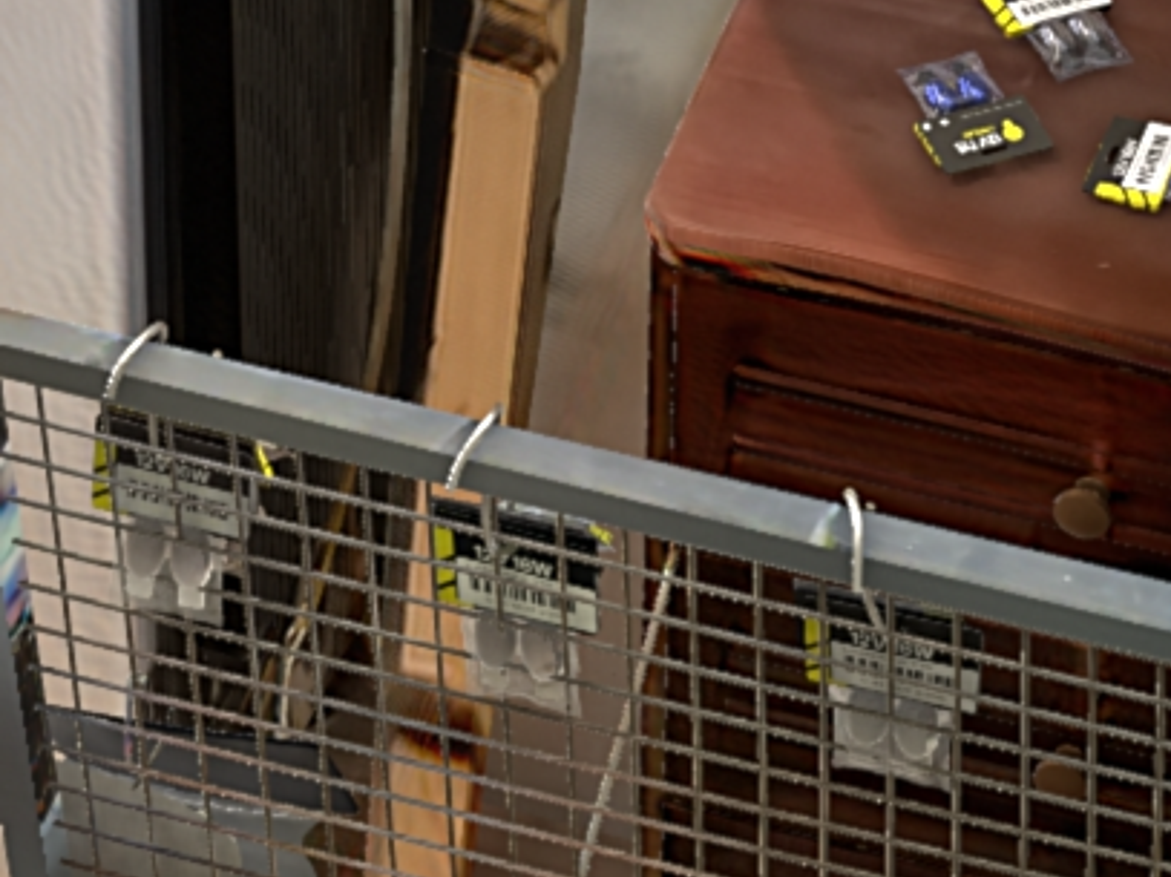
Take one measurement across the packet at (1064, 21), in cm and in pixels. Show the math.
Real span ≈ 5.6 cm
Endpoints: (1007, 37), (1110, 9)
Span in the image = √((1110 - 1007)² + (37 - 9)²) = 107 px
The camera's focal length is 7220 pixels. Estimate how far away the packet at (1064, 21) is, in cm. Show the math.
Depth = focal length · real span / span in the image = 7220 · 5.6 / 107 = 377.9 cm
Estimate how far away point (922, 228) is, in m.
3.509
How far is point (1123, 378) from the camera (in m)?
3.482
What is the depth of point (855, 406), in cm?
354.2
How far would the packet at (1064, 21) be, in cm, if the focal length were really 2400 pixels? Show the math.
Depth = focal length · real span / span in the image = 2400 · 5.6 / 107 = 125.6 cm
